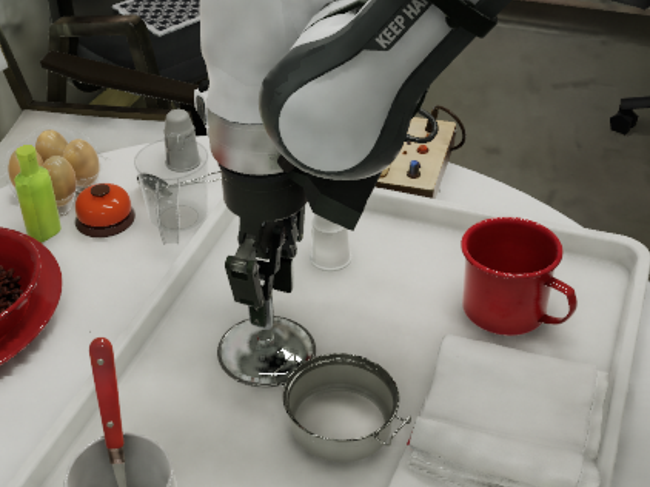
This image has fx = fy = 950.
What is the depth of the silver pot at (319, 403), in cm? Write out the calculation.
Actual size ≈ 10.0 cm
Opposite edges: (321, 356), (366, 457)
Apparent size = sqrt((366 - 321)^2 + (457 - 356)^2) = 111 px
Depth = focal length * actual size / apparent size = 950 * 10.0 / 111 = 85.6 cm
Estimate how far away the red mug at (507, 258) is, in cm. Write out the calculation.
Actual size ≈ 11.4 cm
Opposite edges: (496, 217), (528, 332)
Apparent size = sqrt((528 - 496)^2 + (332 - 217)^2) = 119 px
Depth = focal length * actual size / apparent size = 950 * 11.4 / 119 = 91.0 cm
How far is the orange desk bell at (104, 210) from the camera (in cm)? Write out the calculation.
Actual size ≈ 6.7 cm
Opposite edges: (75, 210), (133, 210)
Apparent size = 133 - 75 = 58 px
Depth = focal length * actual size / apparent size = 950 * 6.7 / 58 = 109.7 cm
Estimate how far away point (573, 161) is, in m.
2.395
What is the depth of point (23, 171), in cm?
104.6
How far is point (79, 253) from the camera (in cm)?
107.4
